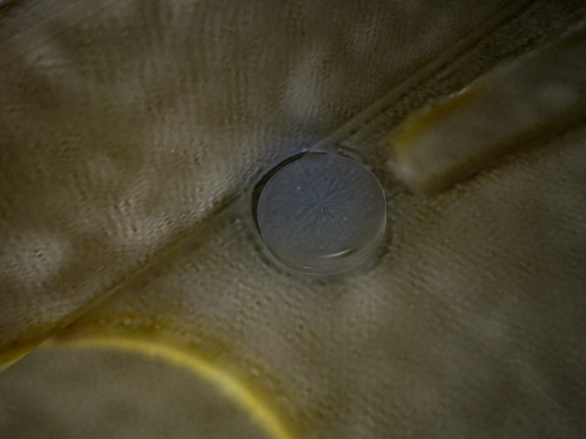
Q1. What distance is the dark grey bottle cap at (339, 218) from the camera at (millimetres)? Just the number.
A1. 143

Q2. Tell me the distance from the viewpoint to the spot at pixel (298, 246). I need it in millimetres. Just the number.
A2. 140

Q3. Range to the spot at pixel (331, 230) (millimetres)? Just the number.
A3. 141

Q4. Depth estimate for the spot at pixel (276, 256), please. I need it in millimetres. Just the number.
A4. 146

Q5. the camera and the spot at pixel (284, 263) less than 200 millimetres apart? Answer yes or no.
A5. Yes.

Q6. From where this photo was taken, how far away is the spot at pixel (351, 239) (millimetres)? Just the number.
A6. 139

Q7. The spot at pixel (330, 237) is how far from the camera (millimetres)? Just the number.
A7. 140

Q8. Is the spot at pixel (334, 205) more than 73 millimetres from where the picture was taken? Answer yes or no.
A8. Yes.

